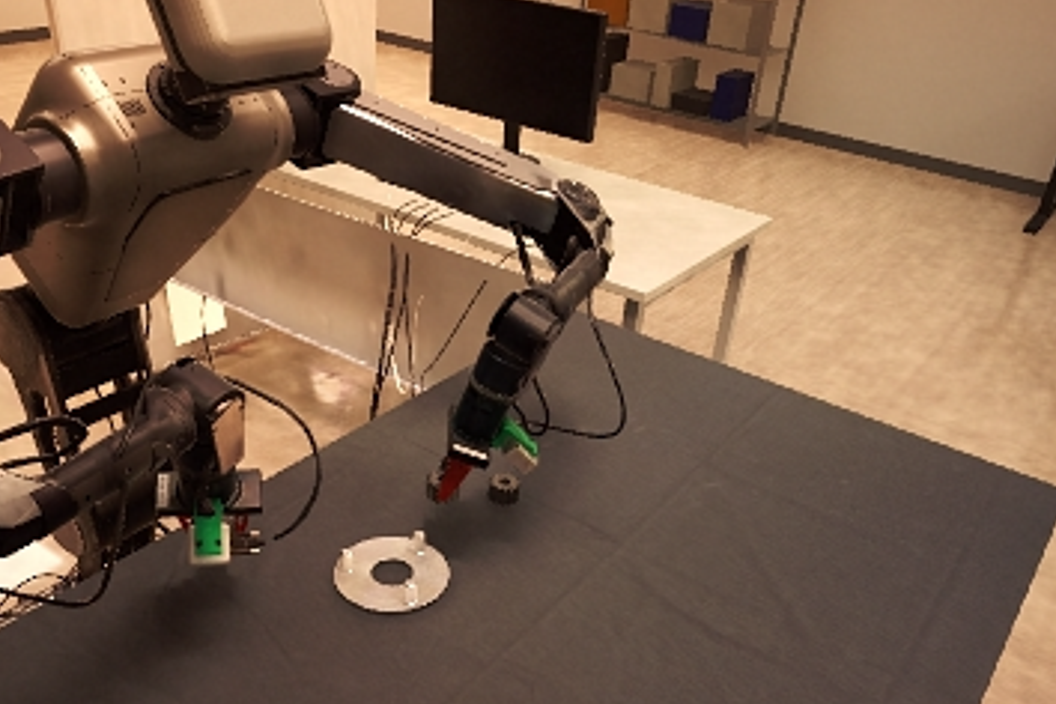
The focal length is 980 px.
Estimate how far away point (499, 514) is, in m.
1.30
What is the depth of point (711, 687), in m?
1.06
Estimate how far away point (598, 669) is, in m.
1.07
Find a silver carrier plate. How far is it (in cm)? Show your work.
Location: (383, 550)
Endpoints: (334, 585), (447, 567)
Size in pixels = √((447 − 334)² + (585 − 567)²) = 114 px
Physical size ≈ 13.6 cm
Depth = focal length × physical size / size in pixels = 980 × 13.6 / 114 = 116.9 cm
